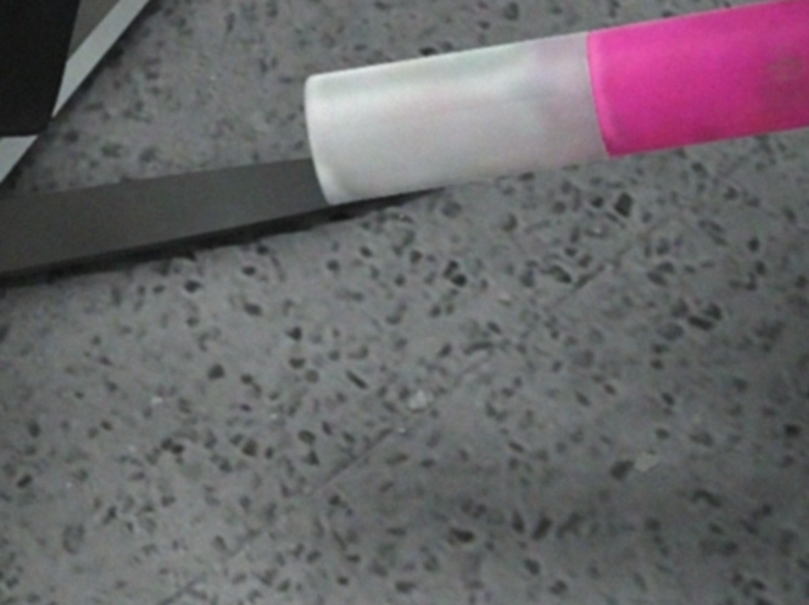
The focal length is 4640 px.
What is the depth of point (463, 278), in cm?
62.9
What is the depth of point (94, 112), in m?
0.661
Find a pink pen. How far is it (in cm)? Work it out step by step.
Pixel: (769, 78)
Edges: (742, 5), (764, 133)
Size in pixels = √((764 − 742)² + (133 − 5)²) = 130 px
Actual size ≈ 1.5 cm
Depth = focal length × actual size ÷ size in pixels = 4640 × 1.5 ÷ 130 = 53.5 cm
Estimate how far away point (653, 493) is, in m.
0.602
